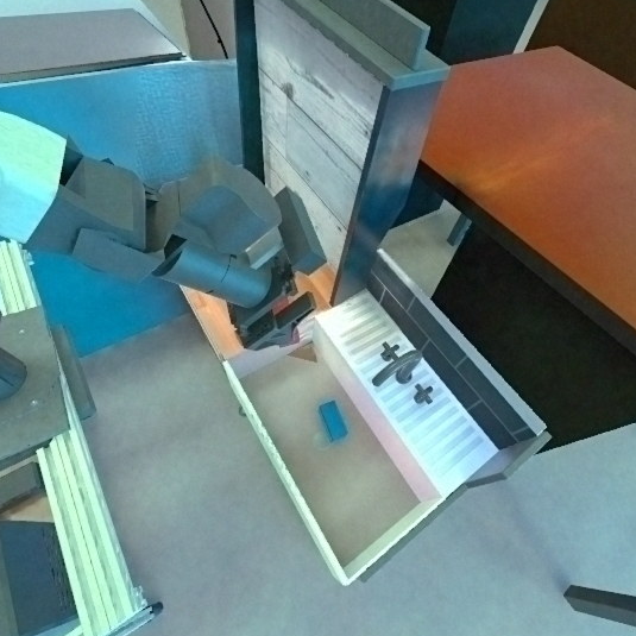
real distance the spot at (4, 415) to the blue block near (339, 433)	0.420m
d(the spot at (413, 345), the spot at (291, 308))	0.282m
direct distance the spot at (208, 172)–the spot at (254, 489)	0.881m
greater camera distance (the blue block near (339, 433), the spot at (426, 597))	the spot at (426, 597)
